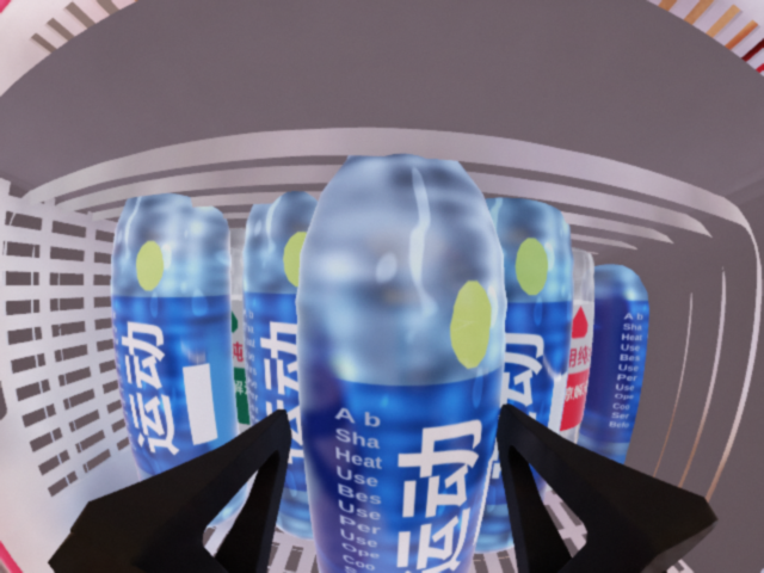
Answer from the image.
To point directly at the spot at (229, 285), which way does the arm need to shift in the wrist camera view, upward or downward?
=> Up.
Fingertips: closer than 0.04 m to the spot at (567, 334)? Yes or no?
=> No.
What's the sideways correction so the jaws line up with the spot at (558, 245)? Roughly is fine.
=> Right: 0.07 m.
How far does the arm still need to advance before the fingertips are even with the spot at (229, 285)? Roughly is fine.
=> 0.07 m.
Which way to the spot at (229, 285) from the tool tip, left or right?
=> Left.
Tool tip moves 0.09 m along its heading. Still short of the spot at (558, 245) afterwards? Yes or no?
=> No.
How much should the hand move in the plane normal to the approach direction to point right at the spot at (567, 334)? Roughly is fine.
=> Right: 0.07 m, up: 0.02 m.
